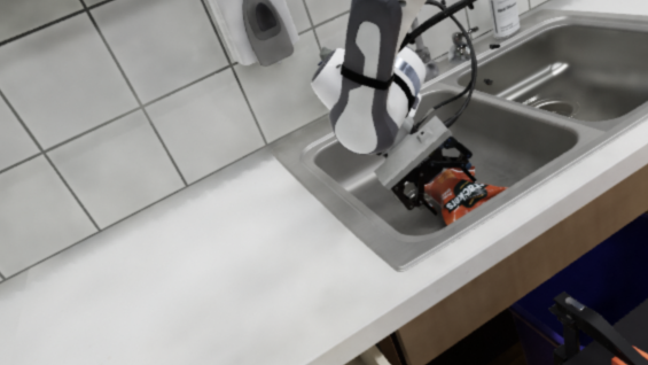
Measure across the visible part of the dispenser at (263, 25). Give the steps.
Actual size ≈ 7.6 cm
Edges: (246, 34), (281, 18)
Size in pixels = √((281 − 246)² + (34 − 18)²) = 38 px
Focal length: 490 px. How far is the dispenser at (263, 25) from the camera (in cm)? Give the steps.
Depth = focal length × actual size / size in pixels = 490 × 7.6 / 38 = 98.0 cm
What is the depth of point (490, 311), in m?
0.753
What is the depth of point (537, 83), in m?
1.232
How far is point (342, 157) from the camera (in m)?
1.088
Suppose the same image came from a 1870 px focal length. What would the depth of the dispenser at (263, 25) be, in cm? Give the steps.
Depth = focal length × actual size / size in pixels = 1870 × 7.6 / 38 = 374.0 cm
